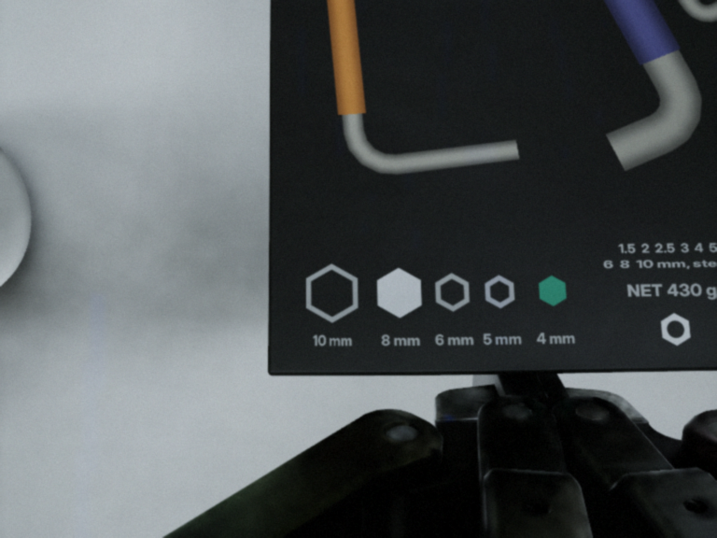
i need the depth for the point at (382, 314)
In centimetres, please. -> 14.2
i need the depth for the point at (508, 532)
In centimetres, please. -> 9.0
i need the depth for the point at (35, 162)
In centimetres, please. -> 27.8
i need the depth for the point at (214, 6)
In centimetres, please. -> 26.5
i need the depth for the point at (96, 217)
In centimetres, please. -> 28.3
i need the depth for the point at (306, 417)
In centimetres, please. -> 30.7
